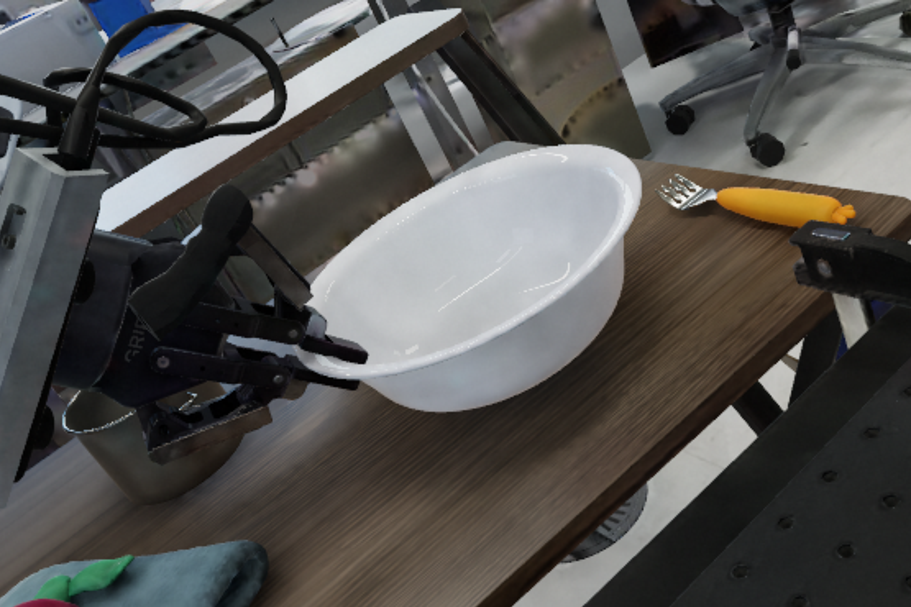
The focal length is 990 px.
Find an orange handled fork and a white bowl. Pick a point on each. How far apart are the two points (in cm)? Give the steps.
Orange handled fork: pixel (757, 209), depth: about 59.2 cm
White bowl: pixel (486, 286), depth: about 62.2 cm
Offset in the image plane: about 17.0 cm
Depth offset = 62.2 - 59.2 = 3.0 cm
Straight-line distance = sqrt(offset in the image plane^2 + depth offset^2) = sqrt(17.0^2 + 3.0^2) = 17.3 cm
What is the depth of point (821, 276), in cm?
43.3
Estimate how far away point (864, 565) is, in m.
0.320
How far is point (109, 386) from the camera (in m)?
0.464
